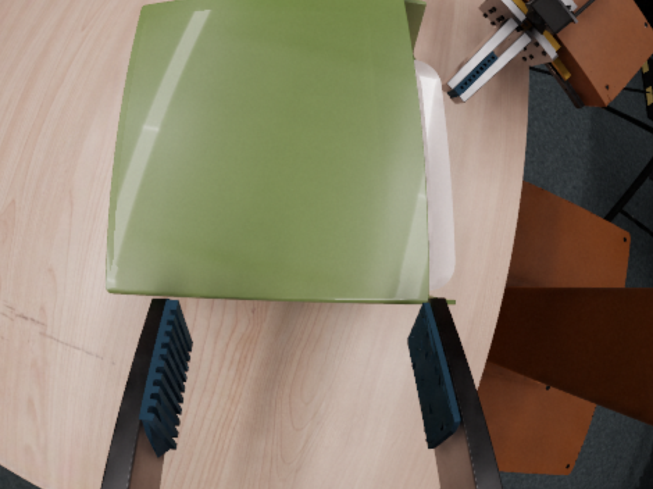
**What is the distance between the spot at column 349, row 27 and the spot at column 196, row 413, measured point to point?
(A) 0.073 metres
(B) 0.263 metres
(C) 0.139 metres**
B

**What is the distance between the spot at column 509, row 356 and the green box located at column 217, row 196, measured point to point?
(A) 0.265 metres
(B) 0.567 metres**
B

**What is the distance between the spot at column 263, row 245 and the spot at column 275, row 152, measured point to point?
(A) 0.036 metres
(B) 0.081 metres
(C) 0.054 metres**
A

